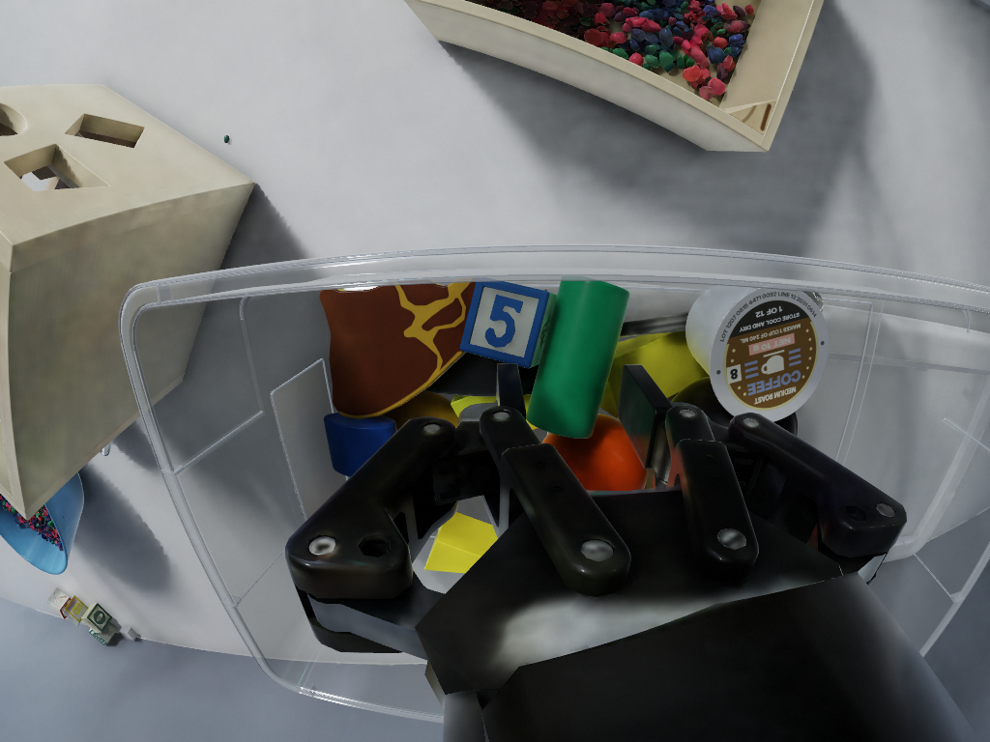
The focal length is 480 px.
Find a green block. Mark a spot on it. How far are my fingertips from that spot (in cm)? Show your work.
Where the fingertips would meet: pixel (567, 388), depth ≈ 17.4 cm
Green block: pixel (577, 329), depth ≈ 17.4 cm
Forward = object depth - fingertip depth = 17.4 - 17.4 = 0.0 cm
Right of the fingertips ≈ 0.4 cm
Down from the fingertips ≈ -2.2 cm
Distance = √(forward² + right² + down²) = √(0.0² + 0.4² + (-2.2)²) = 2.2 cm
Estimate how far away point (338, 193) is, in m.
0.207
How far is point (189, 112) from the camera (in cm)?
18.9
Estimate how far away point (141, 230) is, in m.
0.137
